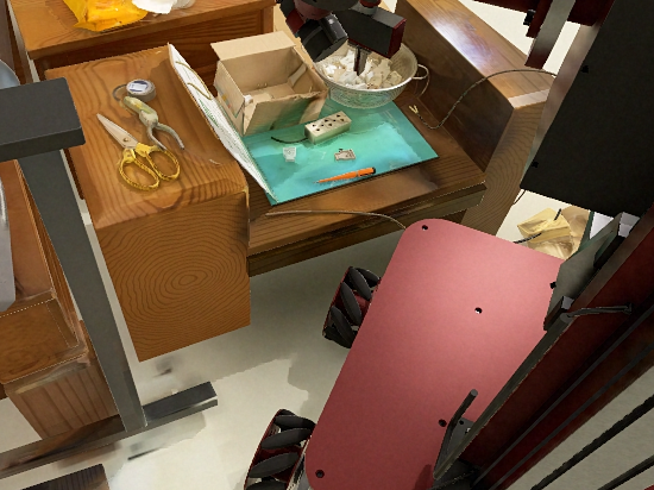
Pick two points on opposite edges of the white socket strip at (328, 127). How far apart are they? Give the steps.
Physical size ≈ 10.8 cm
Endpoints: (306, 136), (350, 119)
Size in the image = √((350 - 306)² + (136 - 119)²) = 47 px
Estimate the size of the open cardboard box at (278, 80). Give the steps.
Physical size ≈ 22.7 cm
Endpoints: (217, 92), (317, 74)
Size in the image = √((317 - 217)² + (92 - 74)²) = 102 px
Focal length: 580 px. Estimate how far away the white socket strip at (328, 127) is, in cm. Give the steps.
Depth = focal length × physical size / size in the image = 580 × 10.8 / 47 = 133.3 cm
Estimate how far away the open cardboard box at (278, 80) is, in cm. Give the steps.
Depth = focal length × physical size / size in the image = 580 × 22.7 / 102 = 129.1 cm
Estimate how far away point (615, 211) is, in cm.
54.8
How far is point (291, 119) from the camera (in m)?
1.315
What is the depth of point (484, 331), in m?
0.982
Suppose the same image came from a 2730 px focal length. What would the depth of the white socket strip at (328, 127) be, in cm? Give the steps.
Depth = focal length × physical size / size in the image = 2730 × 10.8 / 47 = 627.3 cm
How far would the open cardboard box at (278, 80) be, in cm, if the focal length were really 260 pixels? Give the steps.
Depth = focal length × physical size / size in the image = 260 × 22.7 / 102 = 57.9 cm
